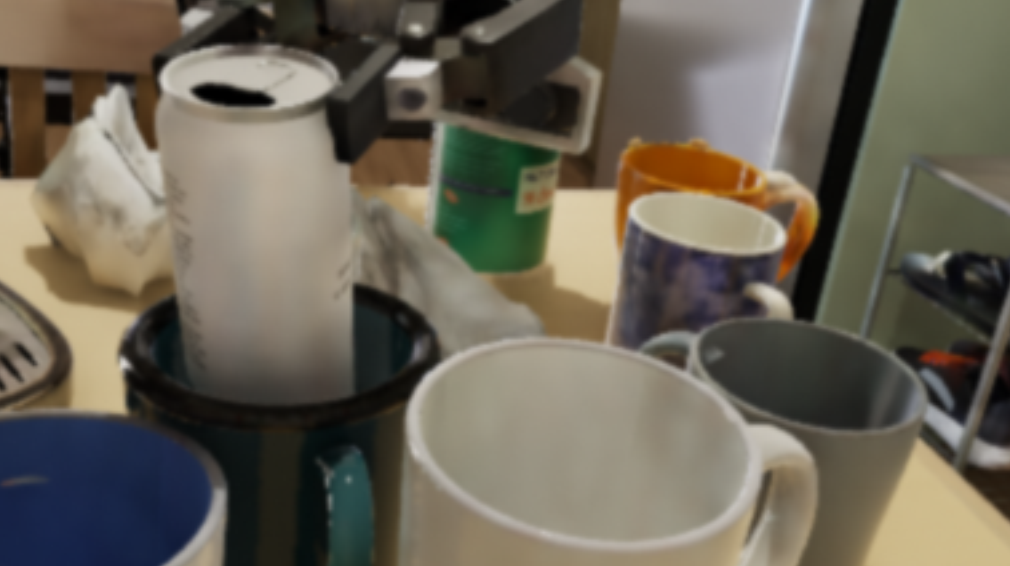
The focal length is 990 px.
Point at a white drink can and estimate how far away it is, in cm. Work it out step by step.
Pixel: (255, 177)
Opposite edges: (168, 235), (349, 214)
Span in the image = √((349 − 168)² + (235 − 214)²) = 182 px
True span ≈ 5.3 cm
Depth = focal length × true span / span in the image = 990 × 5.3 / 182 = 28.8 cm
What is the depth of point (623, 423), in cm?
29.5
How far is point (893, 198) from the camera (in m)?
1.71
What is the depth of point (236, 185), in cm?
27.3
